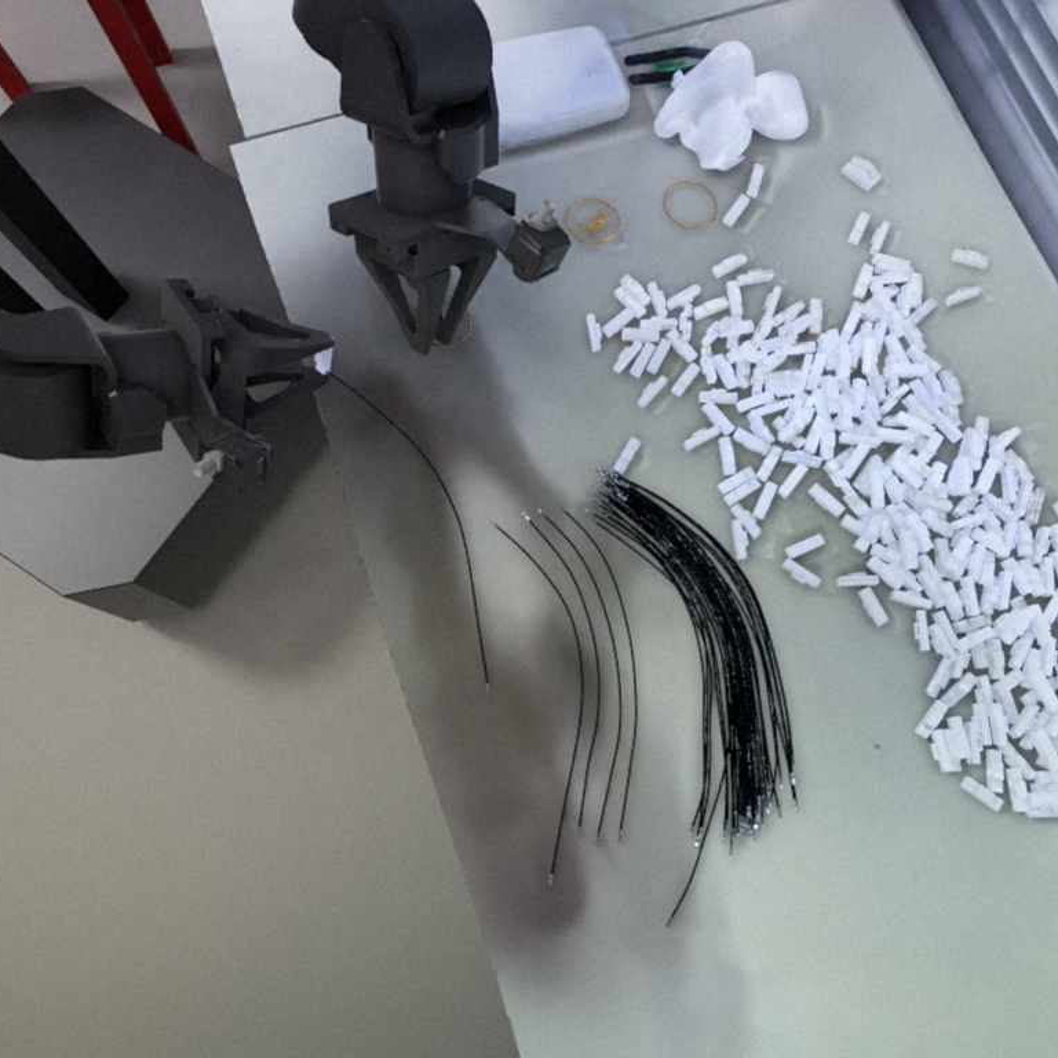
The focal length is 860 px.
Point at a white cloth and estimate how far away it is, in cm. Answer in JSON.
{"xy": [733, 90], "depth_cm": 69.0}
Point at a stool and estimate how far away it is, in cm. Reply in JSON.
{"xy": [120, 21], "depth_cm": 120.4}
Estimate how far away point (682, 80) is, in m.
0.709
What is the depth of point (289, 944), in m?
1.218
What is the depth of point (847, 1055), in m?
0.550
